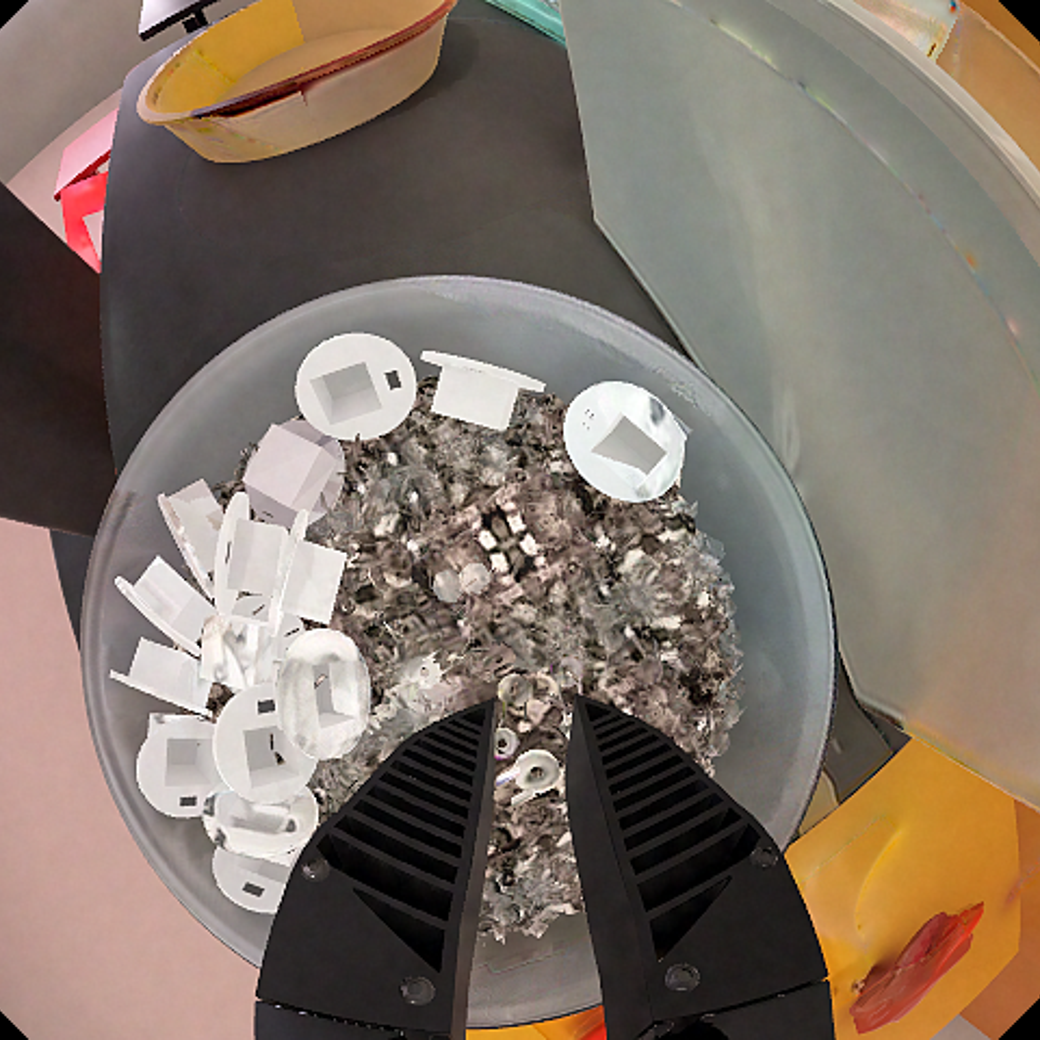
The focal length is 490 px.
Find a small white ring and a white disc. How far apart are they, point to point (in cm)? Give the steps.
Small white ring: pixel (549, 774), depth: about 9.5 cm
White disc: pixel (638, 466), depth: about 14.5 cm
Difference across the image: about 7.7 cm
Depth difference = 14.5 - 9.5 = 5.0 cm
Distance = sqrt(difference across the image^2 + depth difference^2) = sqrt(7.7^2 + 5.0^2) = 9.2 cm
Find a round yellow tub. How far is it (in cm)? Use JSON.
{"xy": [261, 53], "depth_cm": 20.9}
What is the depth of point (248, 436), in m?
0.152
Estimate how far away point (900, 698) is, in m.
0.116
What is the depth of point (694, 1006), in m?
0.031
